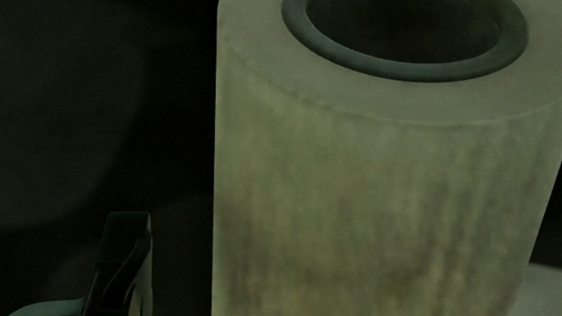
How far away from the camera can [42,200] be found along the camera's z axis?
18.1 centimetres

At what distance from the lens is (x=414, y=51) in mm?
168

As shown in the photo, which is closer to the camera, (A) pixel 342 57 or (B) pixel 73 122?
(A) pixel 342 57

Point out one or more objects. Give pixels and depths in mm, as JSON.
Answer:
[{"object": "white lint roller", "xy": [329, 182], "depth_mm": 131}]

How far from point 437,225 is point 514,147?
1.6 centimetres

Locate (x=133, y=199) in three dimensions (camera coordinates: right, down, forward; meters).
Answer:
(-0.031, 0.009, 0.186)

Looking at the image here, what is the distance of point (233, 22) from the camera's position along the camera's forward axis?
14.0cm

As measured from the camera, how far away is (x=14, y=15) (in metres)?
0.16

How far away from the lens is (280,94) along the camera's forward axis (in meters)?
0.13

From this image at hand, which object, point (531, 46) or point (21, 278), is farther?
point (21, 278)

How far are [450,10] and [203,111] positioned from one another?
2.26 inches

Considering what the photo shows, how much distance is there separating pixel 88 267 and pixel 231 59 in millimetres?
71

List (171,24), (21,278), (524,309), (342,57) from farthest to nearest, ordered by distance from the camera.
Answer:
(524,309) > (21,278) > (171,24) > (342,57)

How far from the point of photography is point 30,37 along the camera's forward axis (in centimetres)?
16.0

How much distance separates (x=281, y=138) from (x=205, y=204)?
0.07 metres

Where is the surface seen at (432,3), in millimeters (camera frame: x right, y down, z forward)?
(27, -28, 161)

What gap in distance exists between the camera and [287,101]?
0.418ft

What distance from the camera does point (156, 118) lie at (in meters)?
0.18
